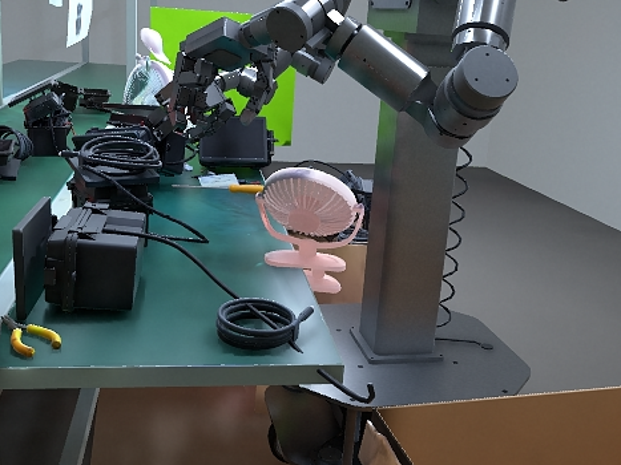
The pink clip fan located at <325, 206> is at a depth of 3.6 feet.
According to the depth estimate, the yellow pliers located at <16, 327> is 2.8 feet from the camera.
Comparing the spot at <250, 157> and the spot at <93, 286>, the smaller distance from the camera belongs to the spot at <93, 286>.
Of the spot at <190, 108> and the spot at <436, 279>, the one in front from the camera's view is the spot at <190, 108>.
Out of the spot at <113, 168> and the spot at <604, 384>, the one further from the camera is the spot at <604, 384>.
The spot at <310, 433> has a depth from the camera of 5.3 feet.
